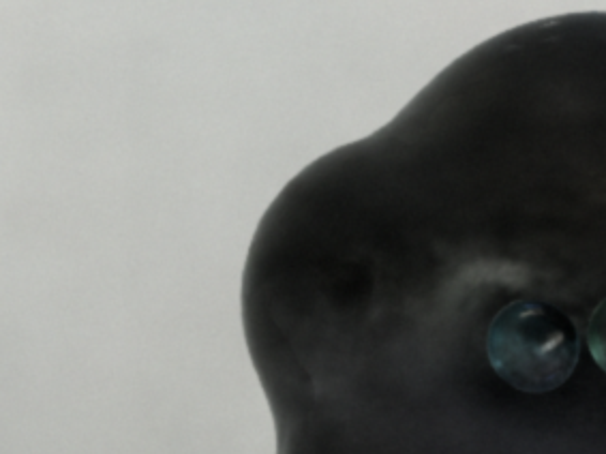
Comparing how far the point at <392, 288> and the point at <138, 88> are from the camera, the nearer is the point at <392, 288>.
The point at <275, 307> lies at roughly 15.9 centimetres from the camera.
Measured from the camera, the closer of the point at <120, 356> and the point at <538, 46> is the point at <538, 46>.
